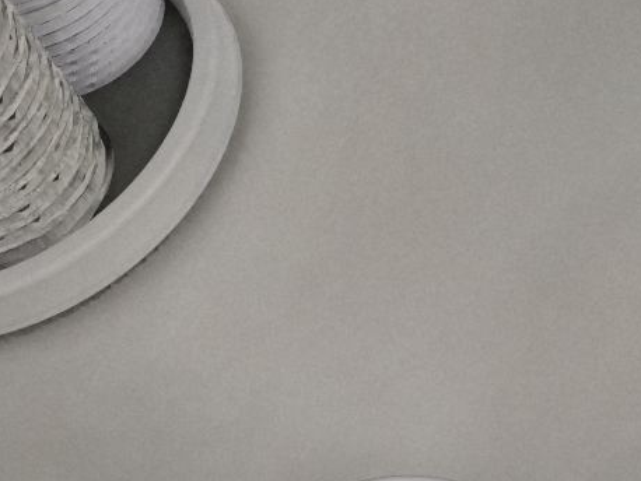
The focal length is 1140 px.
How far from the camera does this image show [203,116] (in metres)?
0.49

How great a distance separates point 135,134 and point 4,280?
8.9cm

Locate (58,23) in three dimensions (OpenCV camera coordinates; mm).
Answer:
(-114, -95, 497)

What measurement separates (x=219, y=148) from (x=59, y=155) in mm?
71

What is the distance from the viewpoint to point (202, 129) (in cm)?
49.0

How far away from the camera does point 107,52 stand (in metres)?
0.52

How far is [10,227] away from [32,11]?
9.7 centimetres

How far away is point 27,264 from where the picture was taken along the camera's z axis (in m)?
0.47

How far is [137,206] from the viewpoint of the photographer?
1.549 ft

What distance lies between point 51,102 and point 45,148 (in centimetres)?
1.9

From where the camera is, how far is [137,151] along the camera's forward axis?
0.50m

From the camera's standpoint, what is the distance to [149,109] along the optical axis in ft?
1.69

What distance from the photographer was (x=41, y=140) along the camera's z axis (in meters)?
0.46

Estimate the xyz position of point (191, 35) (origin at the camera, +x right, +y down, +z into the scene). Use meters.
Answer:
(-0.061, -0.096, 0.535)

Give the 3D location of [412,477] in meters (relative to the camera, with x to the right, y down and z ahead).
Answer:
(0.023, 0.060, 0.292)

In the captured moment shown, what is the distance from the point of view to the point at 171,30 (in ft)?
1.77

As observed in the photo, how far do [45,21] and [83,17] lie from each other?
1.7 cm
